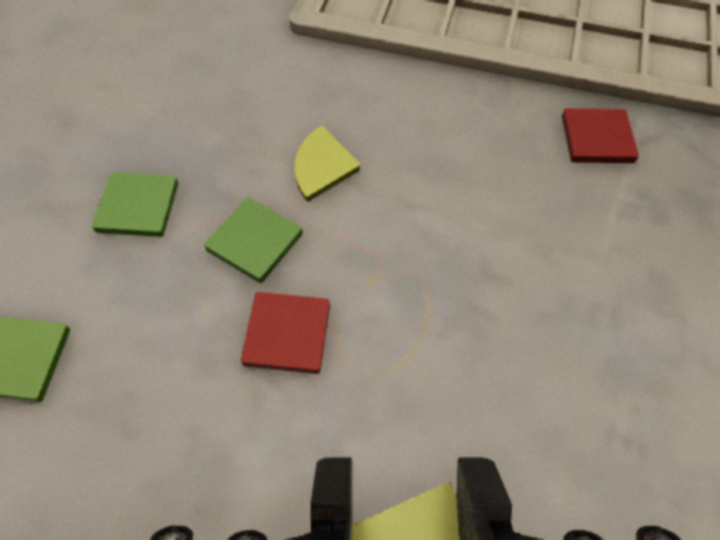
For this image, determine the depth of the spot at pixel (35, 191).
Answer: 22.7 cm, roughly.
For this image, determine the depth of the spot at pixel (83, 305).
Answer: 20.3 cm, roughly.
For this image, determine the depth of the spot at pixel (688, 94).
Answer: 24.5 cm, roughly.
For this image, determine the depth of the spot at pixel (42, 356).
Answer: 19.0 cm, roughly.
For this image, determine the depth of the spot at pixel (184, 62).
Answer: 26.3 cm, roughly.
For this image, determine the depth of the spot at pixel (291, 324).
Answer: 19.6 cm, roughly.
